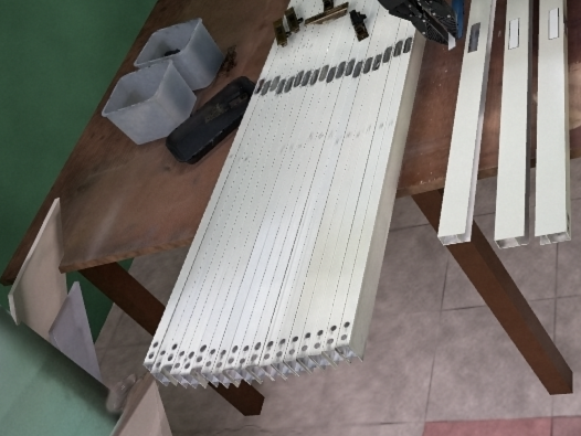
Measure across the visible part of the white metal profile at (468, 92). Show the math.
True size ≈ 4.4 cm
Edge pixels: (458, 91), (485, 95)
Size in the image = √((485 - 458)² + (95 - 91)²) = 27 px
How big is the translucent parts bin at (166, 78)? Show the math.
True size ≈ 29.0 cm
Edge pixels: (127, 135), (205, 27)
Size in the image = √((205 - 127)² + (135 - 27)²) = 133 px
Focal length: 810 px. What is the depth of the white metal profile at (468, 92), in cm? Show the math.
Distance = focal length × true size / size in the image = 810 × 4.4 / 27 = 132.0 cm
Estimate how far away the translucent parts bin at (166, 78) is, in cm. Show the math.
Distance = focal length × true size / size in the image = 810 × 29.0 / 133 = 176.6 cm
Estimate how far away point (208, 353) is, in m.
1.144
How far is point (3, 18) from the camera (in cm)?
270.6
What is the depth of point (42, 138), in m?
2.727
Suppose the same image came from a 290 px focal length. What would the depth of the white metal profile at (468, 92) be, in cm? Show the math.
Distance = focal length × true size / size in the image = 290 × 4.4 / 27 = 47.3 cm
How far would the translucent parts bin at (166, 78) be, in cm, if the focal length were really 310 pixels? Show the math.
Distance = focal length × true size / size in the image = 310 × 29.0 / 133 = 67.6 cm
